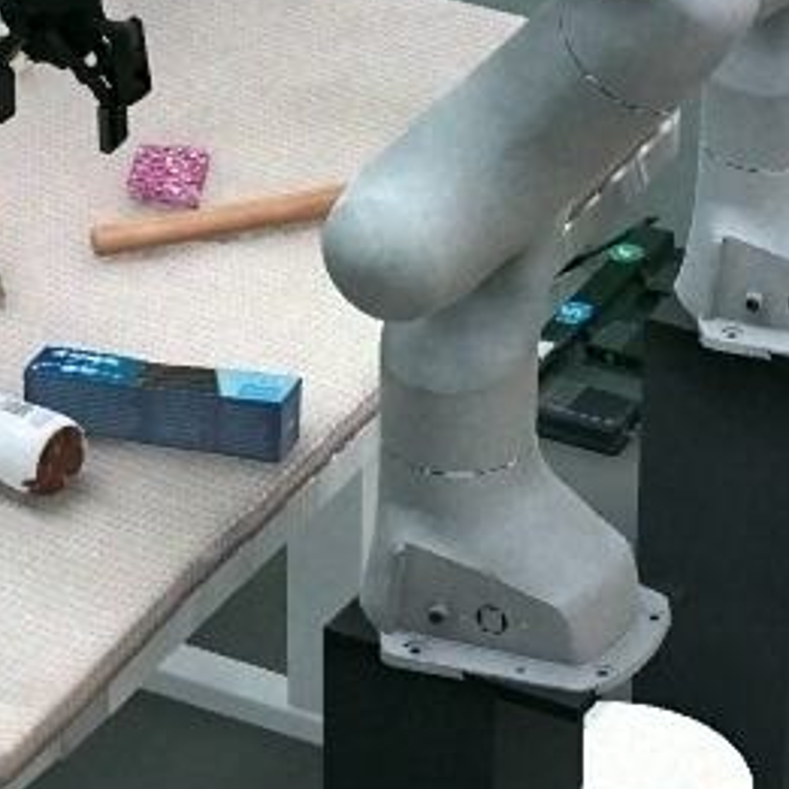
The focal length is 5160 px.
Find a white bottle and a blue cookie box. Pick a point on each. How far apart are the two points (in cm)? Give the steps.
White bottle: at (52, 451), depth: about 378.2 cm
Blue cookie box: at (61, 382), depth: about 386.9 cm
Offset across the image: about 4.9 cm
Depth offset = 386.9 - 378.2 = 8.7 cm
Straight-line distance = sqrt(offset across the image^2 + depth offset^2) = sqrt(4.9^2 + 8.7^2) = 10.0 cm
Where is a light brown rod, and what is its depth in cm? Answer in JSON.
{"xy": [149, 231], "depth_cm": 412.0}
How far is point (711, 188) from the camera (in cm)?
399.0
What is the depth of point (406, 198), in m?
3.42
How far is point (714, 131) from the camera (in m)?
3.96
